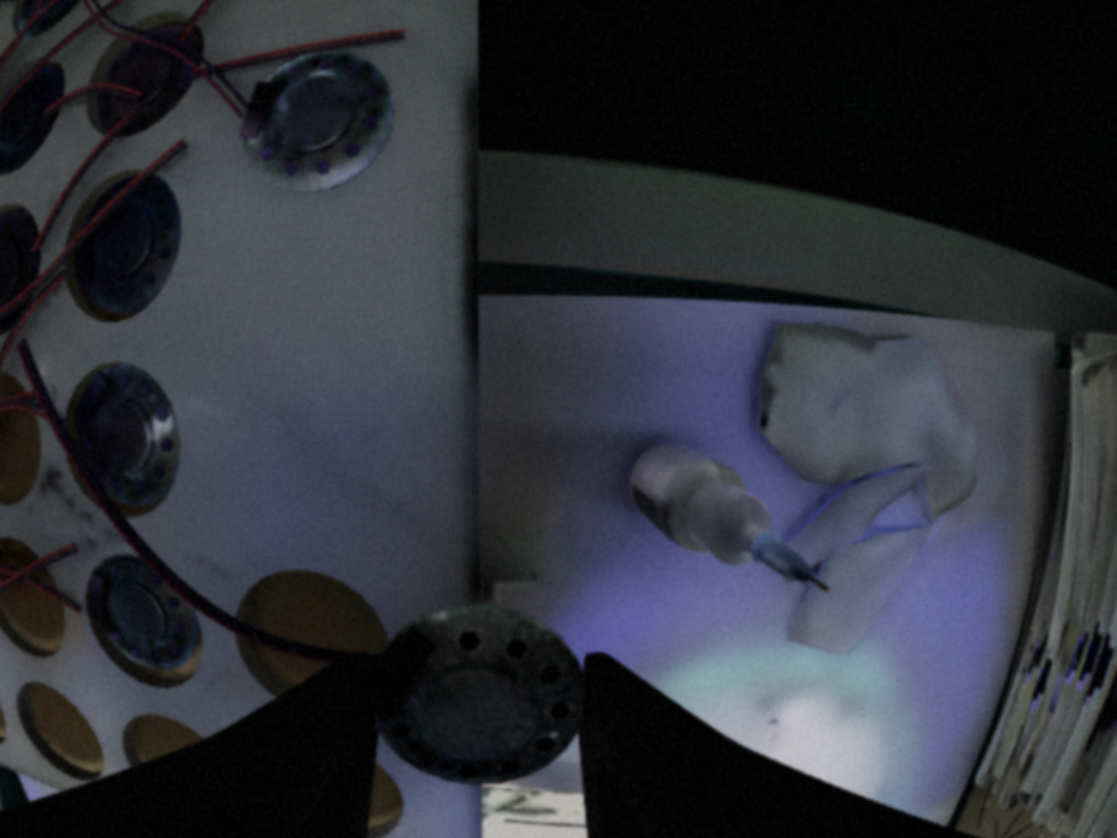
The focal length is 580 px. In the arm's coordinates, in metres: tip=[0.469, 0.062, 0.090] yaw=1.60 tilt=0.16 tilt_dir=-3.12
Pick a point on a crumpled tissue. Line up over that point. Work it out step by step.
Crumpled tissue: at (833, 418)
Where the gripper would land: (485, 491)
Error right in the image ≈ 0.135 m
Error up in the image ≈ 0.027 m
Image right, in the arm's axes = (cos(yaw), sin(yaw)) = (cos(1.60), sin(1.60)) = (-0.029, 1.000)
Image up, in the arm's axes = (-sin(yaw), cos(yaw)) = (-1.000, -0.029)
Move = error right × image right + error up × image up = 0.135 × (-0.029, 1.000) + 0.027 × (-1.000, -0.029) = (-0.031, 0.134) m
Goal = tip + move = (0.469, 0.062) + (-0.031, 0.134) = (0.438, 0.196) m
Distance to move = √((-0.031)² + 0.134²) = 0.138 m
Lined up already (within 0.02 m)? 0.138 ≥ 0.02, so no
